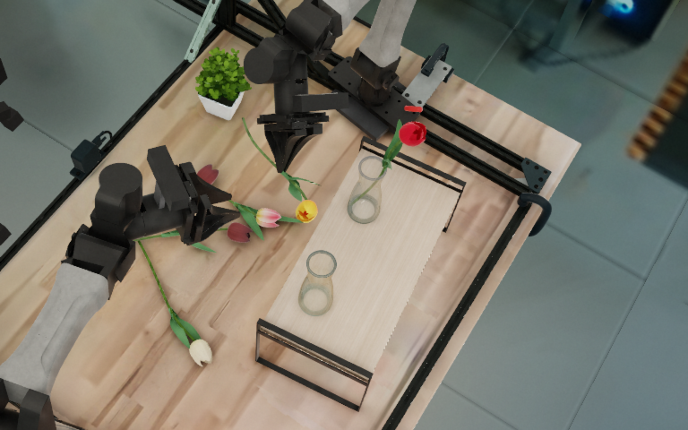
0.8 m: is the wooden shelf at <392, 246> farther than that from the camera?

Yes.

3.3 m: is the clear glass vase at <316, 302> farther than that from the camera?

No.

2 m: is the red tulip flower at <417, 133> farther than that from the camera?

No.

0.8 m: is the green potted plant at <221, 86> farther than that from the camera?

Yes.

